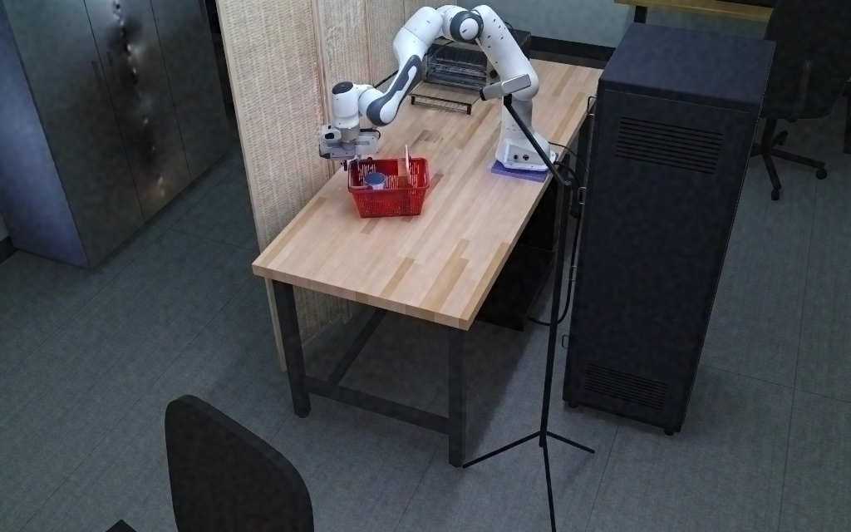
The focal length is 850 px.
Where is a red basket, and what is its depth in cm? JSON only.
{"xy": [388, 170], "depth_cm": 306.4}
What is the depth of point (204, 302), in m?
3.86
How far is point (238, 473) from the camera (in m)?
1.86
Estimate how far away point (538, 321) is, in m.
3.66
